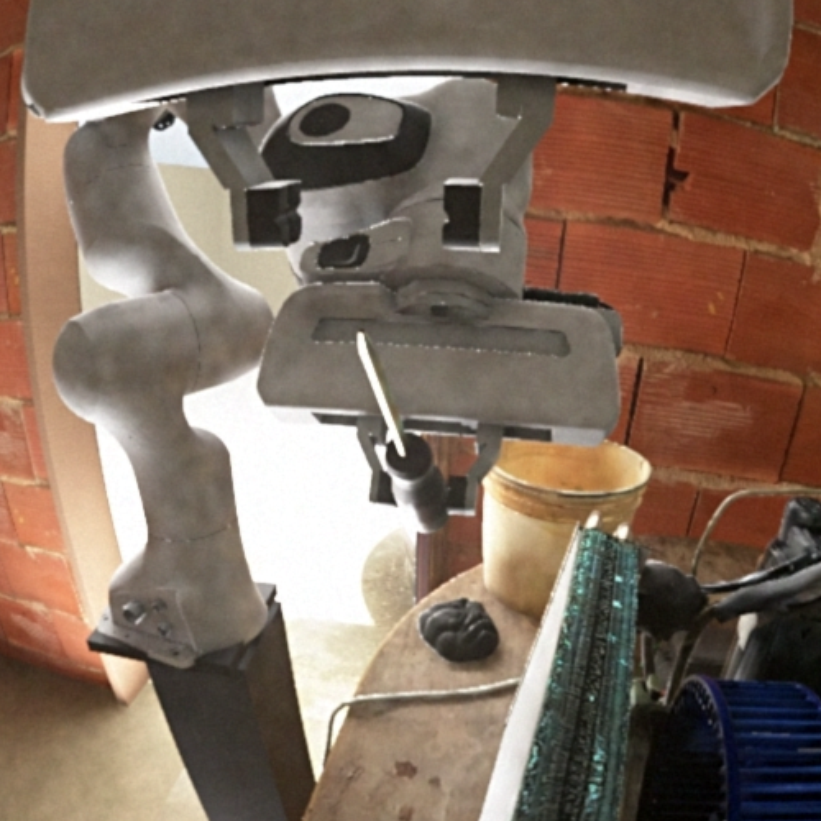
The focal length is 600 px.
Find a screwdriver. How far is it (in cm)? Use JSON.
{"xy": [426, 480], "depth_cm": 27.0}
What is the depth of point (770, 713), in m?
0.269
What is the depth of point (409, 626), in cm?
71.3
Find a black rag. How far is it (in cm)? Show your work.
Position in the image: (458, 636)
Opposite edges: (422, 639), (494, 623)
Span in the image = sqrt((494 - 422)**2 + (639 - 623)**2) = 74 px
Actual span ~ 8.7 cm
Distance = focal length * actual span / span in the image = 600 * 8.7 / 74 = 70.5 cm
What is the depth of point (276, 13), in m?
0.099
